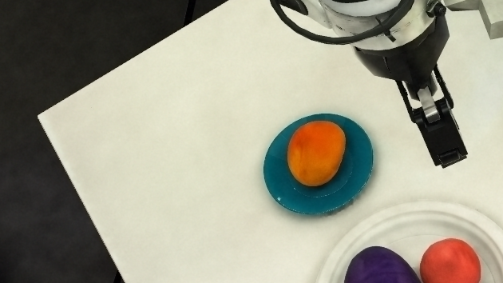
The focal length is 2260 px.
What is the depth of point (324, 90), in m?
2.012
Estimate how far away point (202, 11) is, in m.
3.060
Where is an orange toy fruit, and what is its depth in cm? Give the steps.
Location: (311, 159)
Opposite edges: (304, 184), (325, 121)
Size in pixels = √((325 − 304)² + (184 − 121)²) = 66 px
Actual size ≈ 5.8 cm
Distance = focal length × actual size ÷ size in pixels = 2260 × 5.8 ÷ 66 = 198.6 cm
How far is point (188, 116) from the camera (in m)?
2.034
